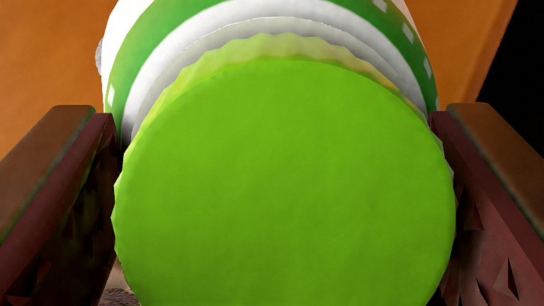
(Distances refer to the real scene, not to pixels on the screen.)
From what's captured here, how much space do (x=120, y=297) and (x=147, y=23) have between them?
192 millimetres

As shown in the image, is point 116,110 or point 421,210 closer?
point 421,210

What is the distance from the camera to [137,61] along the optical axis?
0.072 metres

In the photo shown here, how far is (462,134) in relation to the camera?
0.064 meters

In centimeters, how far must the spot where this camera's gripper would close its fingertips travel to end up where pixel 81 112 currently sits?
2.4

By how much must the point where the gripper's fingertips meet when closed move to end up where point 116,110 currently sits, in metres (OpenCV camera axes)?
(-0.020, -0.008, 0.000)

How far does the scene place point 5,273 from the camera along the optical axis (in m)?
0.043

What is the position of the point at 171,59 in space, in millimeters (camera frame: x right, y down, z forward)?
(-12, -11, 69)

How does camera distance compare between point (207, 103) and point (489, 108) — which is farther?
point (489, 108)

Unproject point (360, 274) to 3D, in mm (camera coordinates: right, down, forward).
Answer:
(8, 11, 52)

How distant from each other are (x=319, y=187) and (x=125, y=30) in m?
0.049

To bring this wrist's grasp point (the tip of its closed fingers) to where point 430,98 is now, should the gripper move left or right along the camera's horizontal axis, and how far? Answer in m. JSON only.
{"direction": "right", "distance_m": 0.020}

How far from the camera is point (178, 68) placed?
65 mm

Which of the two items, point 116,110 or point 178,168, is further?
point 116,110

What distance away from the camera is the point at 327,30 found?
6.4 centimetres

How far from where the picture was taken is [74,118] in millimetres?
67

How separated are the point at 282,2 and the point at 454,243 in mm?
33

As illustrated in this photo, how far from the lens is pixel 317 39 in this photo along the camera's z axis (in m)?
0.060

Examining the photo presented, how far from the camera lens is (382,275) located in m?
0.052

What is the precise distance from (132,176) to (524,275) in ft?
0.104

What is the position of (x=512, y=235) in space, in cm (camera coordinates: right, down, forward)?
(1.9, 0.7, 4.7)

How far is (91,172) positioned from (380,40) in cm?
3.6

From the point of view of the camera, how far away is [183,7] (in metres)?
0.072
